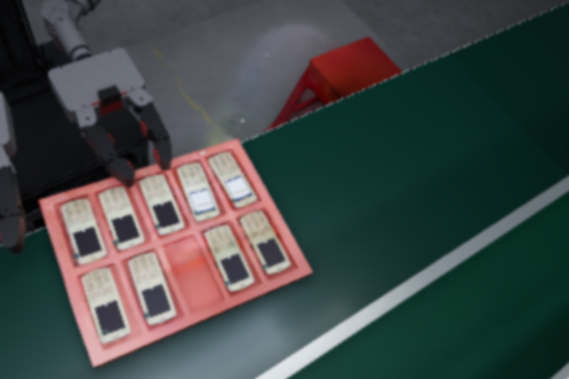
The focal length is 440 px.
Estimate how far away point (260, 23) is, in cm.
232.1
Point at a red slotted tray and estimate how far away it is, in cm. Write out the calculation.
Pixel: (184, 248)
Opposite edges: (65, 285), (270, 197)
Apparent size = sqrt((270 - 65)**2 + (285 - 197)**2) = 223 px
Real size ~ 44.0 cm
Distance from the camera = focal length * real size / apparent size = 440 * 44.0 / 223 = 86.8 cm
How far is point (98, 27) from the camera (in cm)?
216.1
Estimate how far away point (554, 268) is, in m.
0.982
